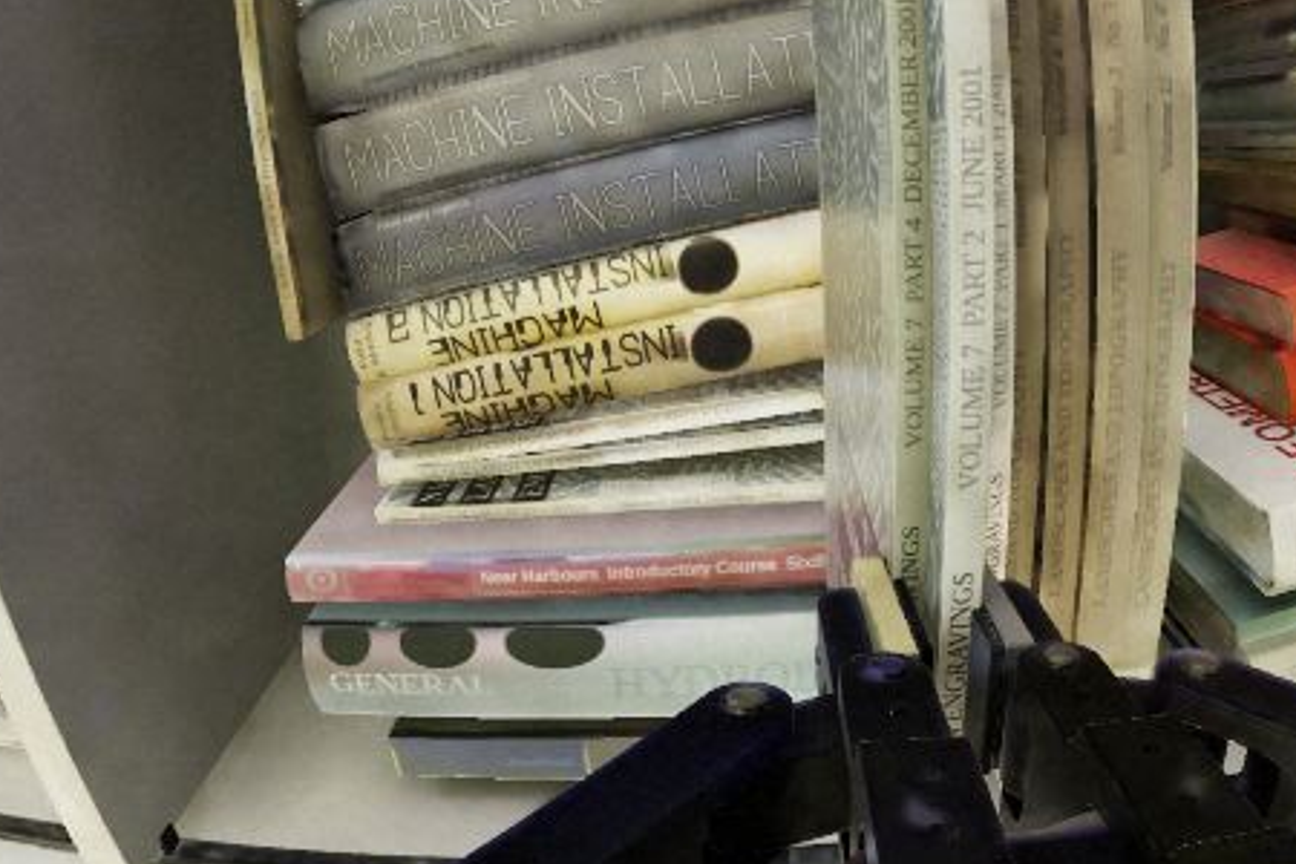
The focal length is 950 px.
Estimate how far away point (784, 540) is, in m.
0.341
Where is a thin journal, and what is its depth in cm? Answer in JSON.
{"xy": [888, 286], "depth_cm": 14.3}
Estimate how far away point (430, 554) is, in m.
0.346
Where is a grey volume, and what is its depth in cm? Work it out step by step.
Position in the image: (712, 73)
Opposite edges: (558, 57), (581, 155)
Size in the image = sqrt((581 - 558)^2 + (155 - 57)^2) = 101 px
True size ≈ 3.8 cm
Distance = focal length * true size / size in the image = 950 * 3.8 / 101 = 35.7 cm
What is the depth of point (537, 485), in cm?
38.5
